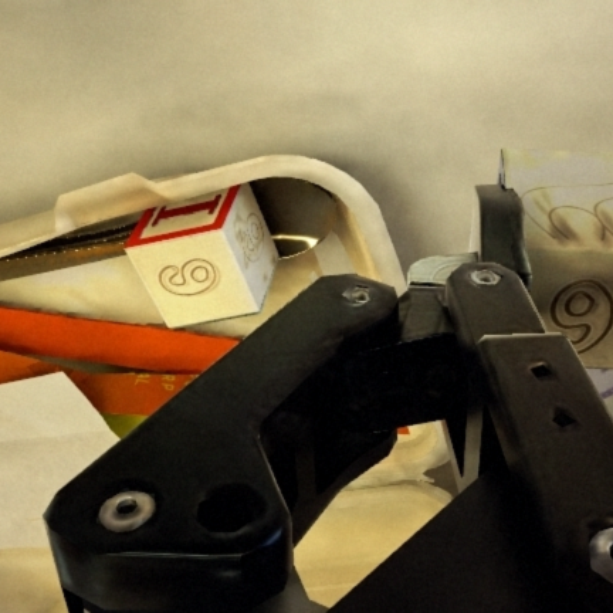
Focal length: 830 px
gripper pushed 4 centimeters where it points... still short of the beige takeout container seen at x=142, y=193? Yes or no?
Yes
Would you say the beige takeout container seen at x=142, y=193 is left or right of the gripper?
left
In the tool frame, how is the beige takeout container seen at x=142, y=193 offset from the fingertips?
Left: 10.7 centimeters, down: 1.6 centimeters, forward: 6.1 centimeters
